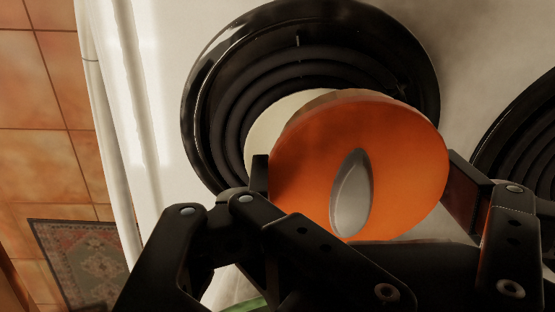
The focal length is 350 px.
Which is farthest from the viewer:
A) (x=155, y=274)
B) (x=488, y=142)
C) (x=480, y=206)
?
(x=488, y=142)

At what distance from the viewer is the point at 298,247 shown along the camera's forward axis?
3.32 inches

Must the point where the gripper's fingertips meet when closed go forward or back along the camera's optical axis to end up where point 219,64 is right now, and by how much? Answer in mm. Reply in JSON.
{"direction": "forward", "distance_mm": 59}

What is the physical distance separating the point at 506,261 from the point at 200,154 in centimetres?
22.1

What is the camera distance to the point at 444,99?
253 millimetres

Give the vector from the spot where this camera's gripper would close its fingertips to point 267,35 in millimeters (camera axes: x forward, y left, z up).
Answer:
(63, 40, 83)

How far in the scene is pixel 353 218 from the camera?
153 millimetres

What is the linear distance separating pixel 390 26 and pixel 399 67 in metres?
0.04

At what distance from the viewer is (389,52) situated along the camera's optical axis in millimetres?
241

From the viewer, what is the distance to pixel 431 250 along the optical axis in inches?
3.63

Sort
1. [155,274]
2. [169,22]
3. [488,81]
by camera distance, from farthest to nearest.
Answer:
[488,81], [169,22], [155,274]

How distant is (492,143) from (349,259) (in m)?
0.24

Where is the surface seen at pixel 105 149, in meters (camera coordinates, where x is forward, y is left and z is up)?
(0.341, 0.167, 0.006)

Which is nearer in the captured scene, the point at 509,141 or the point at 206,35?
the point at 206,35

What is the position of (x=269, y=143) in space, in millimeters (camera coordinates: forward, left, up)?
(249, 6, 9)

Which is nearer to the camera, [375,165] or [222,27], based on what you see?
[375,165]

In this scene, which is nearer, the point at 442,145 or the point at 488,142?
the point at 442,145

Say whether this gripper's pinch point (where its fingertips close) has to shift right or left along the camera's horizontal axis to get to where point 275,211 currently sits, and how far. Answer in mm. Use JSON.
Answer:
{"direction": "left", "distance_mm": 34}

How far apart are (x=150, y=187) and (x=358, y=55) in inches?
7.46

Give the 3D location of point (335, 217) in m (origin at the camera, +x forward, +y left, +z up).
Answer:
(0.153, -0.025, -0.027)

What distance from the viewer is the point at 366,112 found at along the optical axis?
130 millimetres

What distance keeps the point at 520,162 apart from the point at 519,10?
117 mm

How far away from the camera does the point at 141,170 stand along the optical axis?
276 millimetres

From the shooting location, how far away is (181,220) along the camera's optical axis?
0.342ft

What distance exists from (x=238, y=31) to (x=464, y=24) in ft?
0.47

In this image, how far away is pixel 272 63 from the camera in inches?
8.81

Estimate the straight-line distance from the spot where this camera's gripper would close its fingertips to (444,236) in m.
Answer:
0.22
